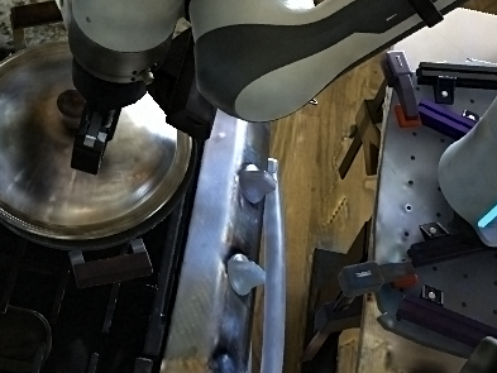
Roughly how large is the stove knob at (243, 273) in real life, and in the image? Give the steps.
True span ≈ 3.8 cm
Opposite edges: (231, 286), (254, 263)
Span in pixels = √((254 − 231)² + (286 − 263)²) = 33 px
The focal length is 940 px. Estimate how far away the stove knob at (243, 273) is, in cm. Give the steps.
Distance from the camera = focal length × true span ÷ span in pixels = 940 × 3.8 ÷ 33 = 108.2 cm
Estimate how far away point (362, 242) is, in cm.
161.4
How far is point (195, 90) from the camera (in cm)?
79.8
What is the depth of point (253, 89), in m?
0.67
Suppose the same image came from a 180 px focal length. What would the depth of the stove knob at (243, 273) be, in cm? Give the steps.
Distance from the camera = focal length × true span ÷ span in pixels = 180 × 3.8 ÷ 33 = 20.7 cm
